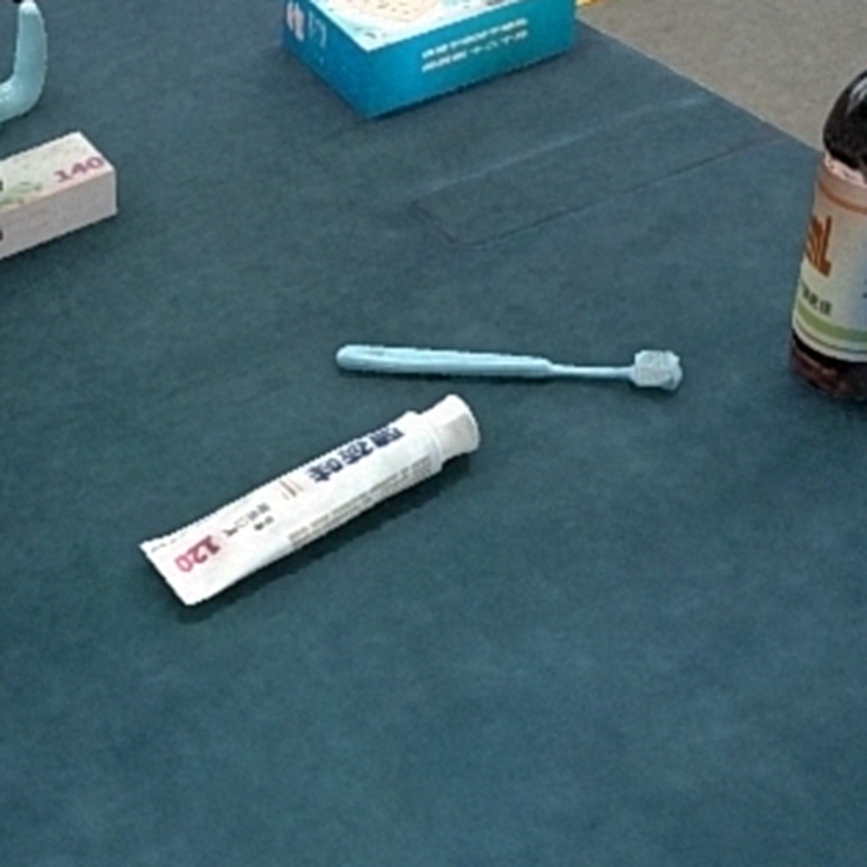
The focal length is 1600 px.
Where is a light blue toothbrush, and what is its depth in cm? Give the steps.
Pixel: (398, 360)
Edge pixels: (337, 364), (681, 370)
Apparent size = √((681 - 337)² + (370 - 364)²) = 344 px
Physical size ≈ 18.7 cm
Distance = focal length × physical size / apparent size = 1600 × 18.7 / 344 = 87.0 cm
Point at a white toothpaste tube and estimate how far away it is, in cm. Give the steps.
Pixel: (191, 553)
Edge pixels: (163, 576), (438, 440)
Apparent size = √((438 - 163)² + (576 - 440)²) = 307 px
Physical size ≈ 15.6 cm
Distance = focal length × physical size / apparent size = 1600 × 15.6 / 307 = 81.3 cm
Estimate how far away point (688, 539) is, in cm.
78.0
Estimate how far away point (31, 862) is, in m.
0.699
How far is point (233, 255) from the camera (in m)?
0.998
